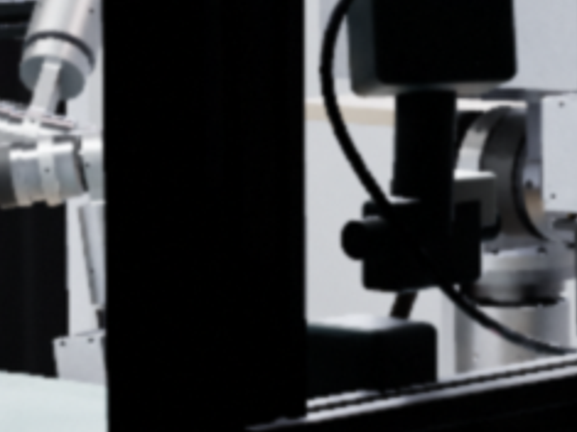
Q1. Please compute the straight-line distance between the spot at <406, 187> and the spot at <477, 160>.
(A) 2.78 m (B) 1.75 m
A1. (B)

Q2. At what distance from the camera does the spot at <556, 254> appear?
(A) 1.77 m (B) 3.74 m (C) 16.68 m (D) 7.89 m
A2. (B)

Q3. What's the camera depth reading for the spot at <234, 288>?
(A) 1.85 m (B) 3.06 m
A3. (A)

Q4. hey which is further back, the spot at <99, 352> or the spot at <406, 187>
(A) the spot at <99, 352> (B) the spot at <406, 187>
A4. (A)

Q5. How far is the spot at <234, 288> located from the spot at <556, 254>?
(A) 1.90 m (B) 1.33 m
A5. (A)

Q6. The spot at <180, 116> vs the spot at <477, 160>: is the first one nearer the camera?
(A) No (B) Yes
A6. (B)

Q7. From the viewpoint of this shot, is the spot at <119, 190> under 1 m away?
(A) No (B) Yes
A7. (A)

